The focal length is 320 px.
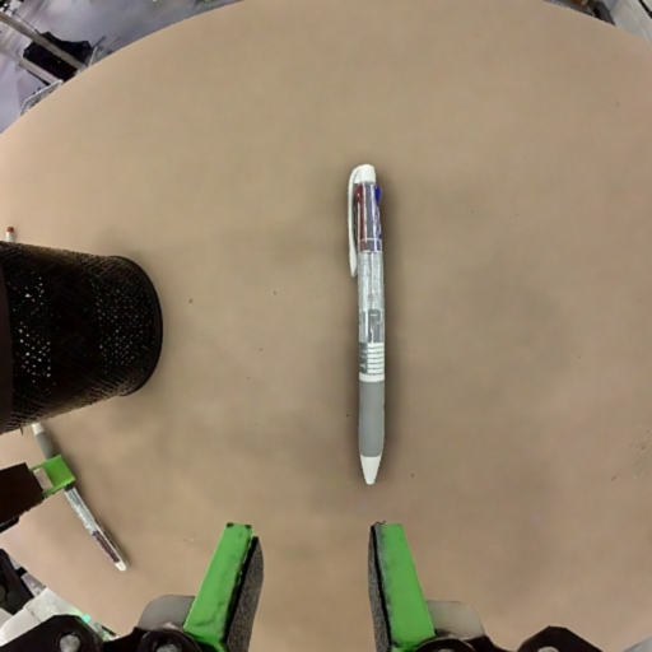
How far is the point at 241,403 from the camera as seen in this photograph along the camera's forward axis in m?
0.152

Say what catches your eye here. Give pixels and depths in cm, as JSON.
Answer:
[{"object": "black mesh pen holder", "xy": [116, 288], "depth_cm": 12.7}]

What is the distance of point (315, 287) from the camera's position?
0.469 feet

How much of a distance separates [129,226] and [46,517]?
302 millimetres

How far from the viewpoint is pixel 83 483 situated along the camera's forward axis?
0.586 feet

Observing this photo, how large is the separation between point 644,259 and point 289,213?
0.637 feet

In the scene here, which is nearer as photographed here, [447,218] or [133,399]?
[447,218]

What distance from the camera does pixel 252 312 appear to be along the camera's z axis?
14.8 centimetres

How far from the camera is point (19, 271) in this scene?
0.252 feet

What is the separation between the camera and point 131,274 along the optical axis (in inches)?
5.72

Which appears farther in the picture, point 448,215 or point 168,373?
point 168,373

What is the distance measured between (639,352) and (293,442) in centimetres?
19.3

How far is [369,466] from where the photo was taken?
0.438 ft

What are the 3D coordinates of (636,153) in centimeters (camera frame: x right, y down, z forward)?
(18.3, -10.2, 10.9)

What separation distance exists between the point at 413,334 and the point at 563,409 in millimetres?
88

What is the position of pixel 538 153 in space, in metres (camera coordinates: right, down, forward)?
(0.106, -0.086, 0.122)

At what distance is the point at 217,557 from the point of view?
0.193ft
